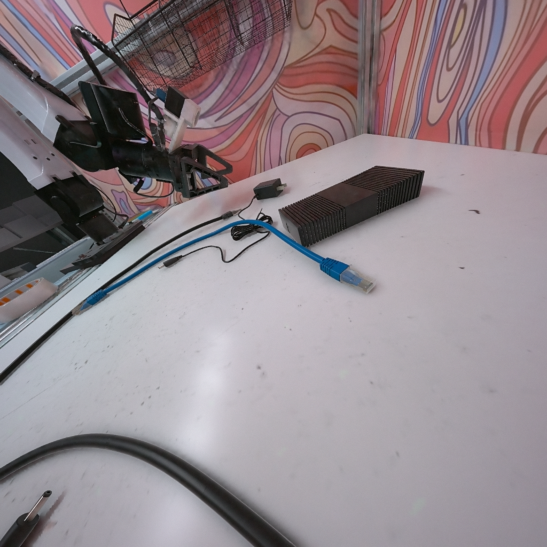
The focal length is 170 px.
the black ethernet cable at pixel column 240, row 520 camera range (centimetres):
6.3
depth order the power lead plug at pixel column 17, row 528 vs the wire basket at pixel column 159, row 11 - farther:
wire basket
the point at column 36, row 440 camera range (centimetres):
12.1
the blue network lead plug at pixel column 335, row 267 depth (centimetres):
13.5
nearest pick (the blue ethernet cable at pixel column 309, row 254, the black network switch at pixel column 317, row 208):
blue ethernet cable
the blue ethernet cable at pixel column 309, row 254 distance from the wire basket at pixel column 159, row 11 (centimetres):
53.7
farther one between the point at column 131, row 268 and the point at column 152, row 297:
point at column 131, row 268
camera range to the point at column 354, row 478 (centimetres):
6.6
